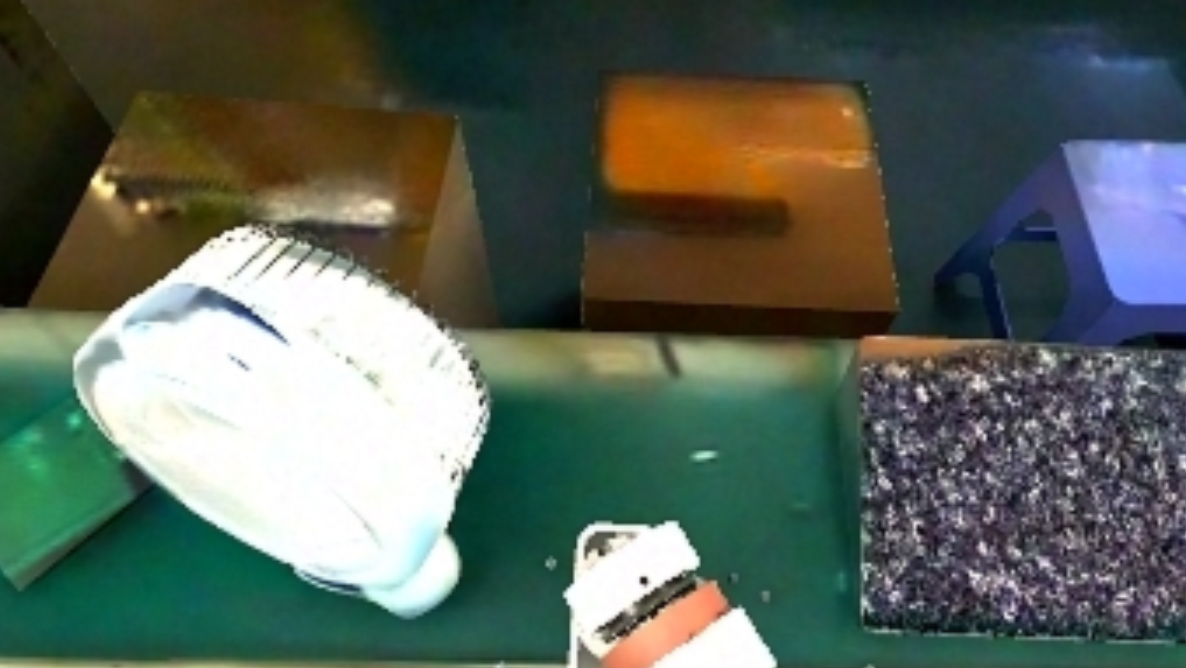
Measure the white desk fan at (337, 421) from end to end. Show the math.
Physical size ≈ 21.0 cm
Opposite edges: (146, 294), (454, 499)
Apparent size = √((454 - 146)² + (499 - 294)²) = 370 px
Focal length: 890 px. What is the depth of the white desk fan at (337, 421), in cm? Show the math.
Distance from the camera = focal length × physical size / apparent size = 890 × 21.0 / 370 = 50.5 cm
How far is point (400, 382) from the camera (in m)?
0.527
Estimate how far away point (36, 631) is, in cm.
62.7
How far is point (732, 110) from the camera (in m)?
1.193
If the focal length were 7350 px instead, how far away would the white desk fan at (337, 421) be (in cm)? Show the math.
Distance from the camera = focal length × physical size / apparent size = 7350 × 21.0 / 370 = 417.2 cm
